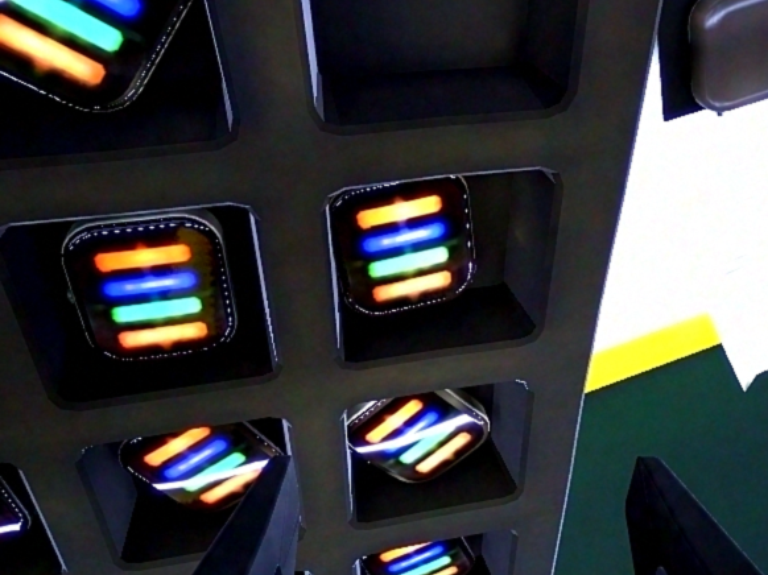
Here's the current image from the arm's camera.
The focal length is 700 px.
Q: How much do the fingers need to go left or right to get in line with the watch at 165,296?
[1] 0.077 m to the left
[2] 0.077 m to the right
A: [1] 0.077 m to the left
Q: Is the point at 726,339 inside 0.2 m of the manipulator's finger tips?
[1] Yes
[2] No
A: [2] No
Q: Determine the left-right offset of the point at 25,559 from the fingertips.
[1] 0.140 m to the right
[2] 0.140 m to the left
A: [2] 0.140 m to the left
Q: Give me the depth of the watch at 165,296.
[1] 0.191 m
[2] 0.091 m
A: [1] 0.191 m
Q: Please estimate how far the point at 25,559 lies ahead of the gripper tips along its pointing axis.
[1] 0.028 m
[2] 0.061 m
A: [2] 0.061 m
